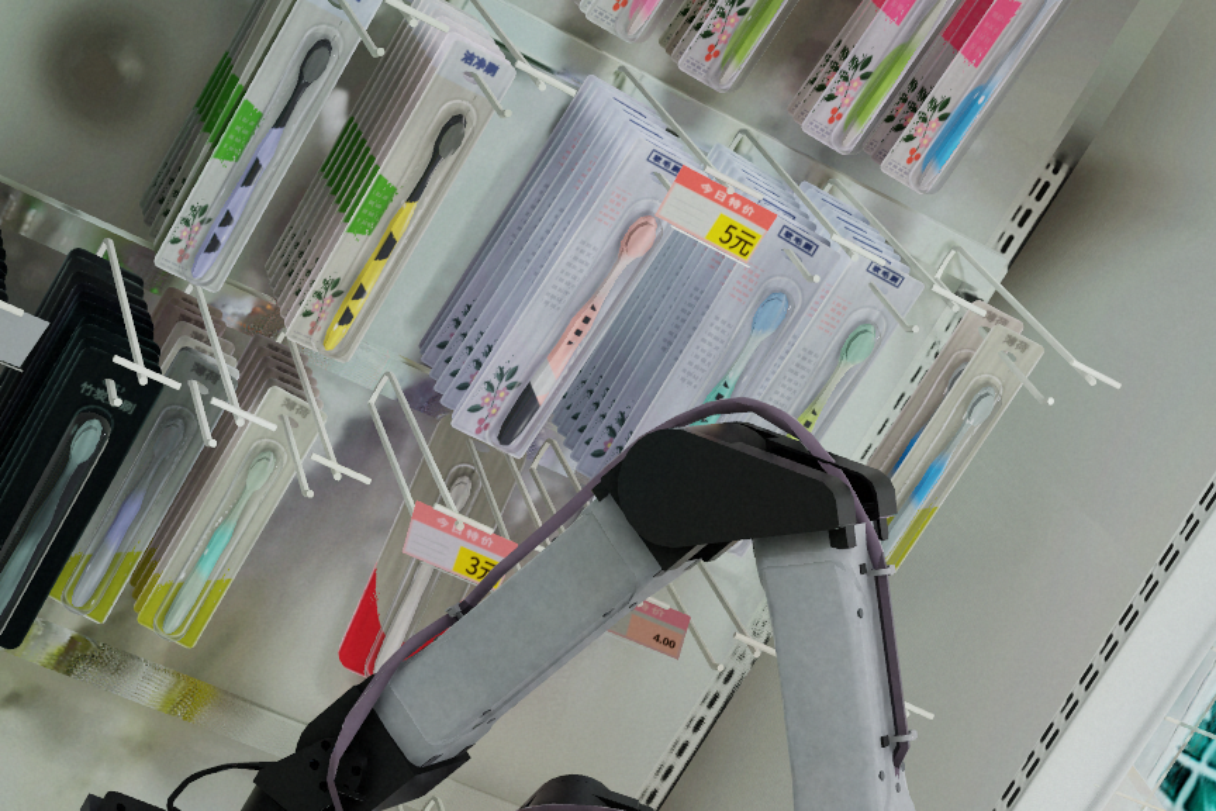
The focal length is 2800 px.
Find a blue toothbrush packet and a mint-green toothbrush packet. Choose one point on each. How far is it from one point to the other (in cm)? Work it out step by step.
Blue toothbrush packet: pixel (931, 149), depth: about 196.2 cm
Mint-green toothbrush packet: pixel (218, 561), depth: about 189.2 cm
Difference in the image plane: about 56.4 cm
Depth difference = 196.2 - 189.2 = 7.0 cm
Total distance = sqrt(difference in the image plane^2 + depth difference^2) = sqrt(56.4^2 + 7.0^2) = 56.8 cm
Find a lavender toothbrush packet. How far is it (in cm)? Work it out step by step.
Location: (224, 192)
Edge pixels: (185, 280), (336, 7)
Apparent size = sqrt((336 - 185)^2 + (280 - 7)^2) = 312 px
True size: about 20.2 cm
Distance from the camera = focal length * true size / apparent size = 2800 * 20.2 / 312 = 181.3 cm
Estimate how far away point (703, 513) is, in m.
1.47
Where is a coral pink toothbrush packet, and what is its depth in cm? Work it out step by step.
Location: (508, 386)
Edge pixels: (485, 443), (674, 155)
Apparent size = sqrt((674 - 485)^2 + (443 - 155)^2) = 344 px
True size: about 23.0 cm
Distance from the camera = focal length * true size / apparent size = 2800 * 23.0 / 344 = 187.2 cm
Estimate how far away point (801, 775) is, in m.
1.47
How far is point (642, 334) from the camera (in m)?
1.94
